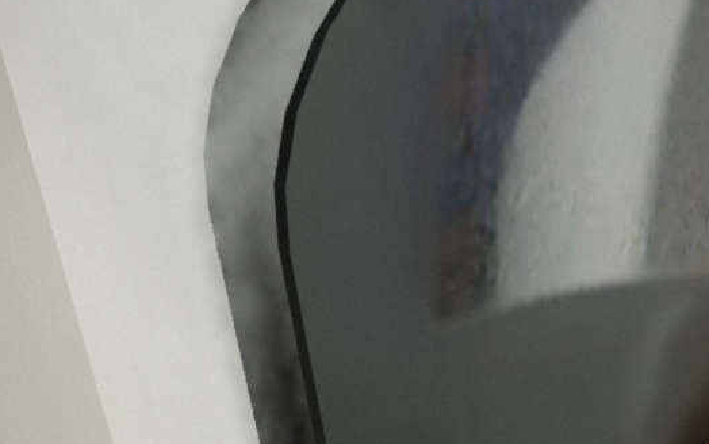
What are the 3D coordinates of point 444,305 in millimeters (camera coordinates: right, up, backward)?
(20, -19, -223)

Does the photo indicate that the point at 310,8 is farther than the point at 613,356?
No

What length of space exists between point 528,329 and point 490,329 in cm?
1.3

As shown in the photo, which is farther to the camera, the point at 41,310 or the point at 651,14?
the point at 41,310

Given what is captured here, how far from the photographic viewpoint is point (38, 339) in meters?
0.299

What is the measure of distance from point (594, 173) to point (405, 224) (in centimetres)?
5.8

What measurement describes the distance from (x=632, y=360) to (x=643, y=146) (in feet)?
0.194

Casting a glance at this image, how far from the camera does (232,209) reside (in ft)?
0.812

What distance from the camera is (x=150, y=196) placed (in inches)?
9.06

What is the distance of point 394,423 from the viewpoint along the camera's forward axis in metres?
0.225

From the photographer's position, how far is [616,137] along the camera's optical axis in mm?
244

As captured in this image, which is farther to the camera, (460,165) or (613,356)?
(613,356)

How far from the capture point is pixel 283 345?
0.266 m

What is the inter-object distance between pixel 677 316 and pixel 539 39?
3.92 inches

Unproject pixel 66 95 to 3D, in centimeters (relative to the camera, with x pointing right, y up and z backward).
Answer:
(-6.5, 2.9, -22.9)

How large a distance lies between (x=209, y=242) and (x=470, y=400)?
0.233 ft

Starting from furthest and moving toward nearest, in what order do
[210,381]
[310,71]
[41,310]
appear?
[41,310] → [210,381] → [310,71]

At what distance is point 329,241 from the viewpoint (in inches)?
8.05

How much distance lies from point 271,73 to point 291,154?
52 mm

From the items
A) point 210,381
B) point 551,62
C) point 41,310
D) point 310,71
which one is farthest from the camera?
point 41,310

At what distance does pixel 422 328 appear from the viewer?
221mm

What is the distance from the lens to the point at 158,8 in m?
0.219

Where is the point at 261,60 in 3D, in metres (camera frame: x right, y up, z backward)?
(-0.022, 0.038, -0.239)
